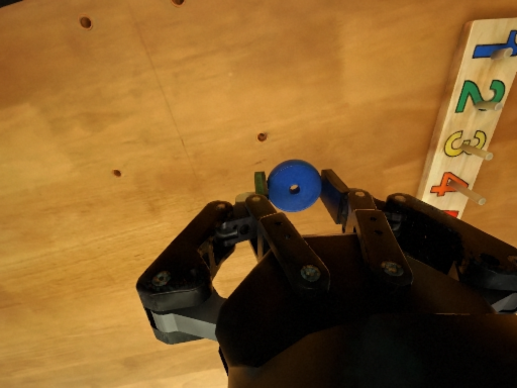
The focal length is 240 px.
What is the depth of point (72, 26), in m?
0.20
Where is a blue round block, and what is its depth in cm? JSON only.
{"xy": [294, 175], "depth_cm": 15.6}
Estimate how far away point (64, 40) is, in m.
0.20
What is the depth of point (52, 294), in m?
0.33
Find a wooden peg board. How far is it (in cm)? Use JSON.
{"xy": [483, 41], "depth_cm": 20.2}
